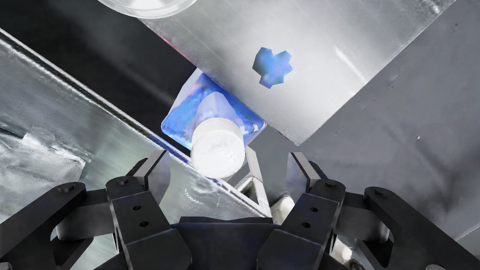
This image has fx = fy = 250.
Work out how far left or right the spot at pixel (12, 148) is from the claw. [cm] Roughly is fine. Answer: left by 16
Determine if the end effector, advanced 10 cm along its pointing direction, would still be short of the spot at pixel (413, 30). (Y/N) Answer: N
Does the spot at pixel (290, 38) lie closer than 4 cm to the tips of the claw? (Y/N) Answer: N
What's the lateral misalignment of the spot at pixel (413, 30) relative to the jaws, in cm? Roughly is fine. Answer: right by 14
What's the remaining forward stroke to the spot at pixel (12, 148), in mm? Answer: 43
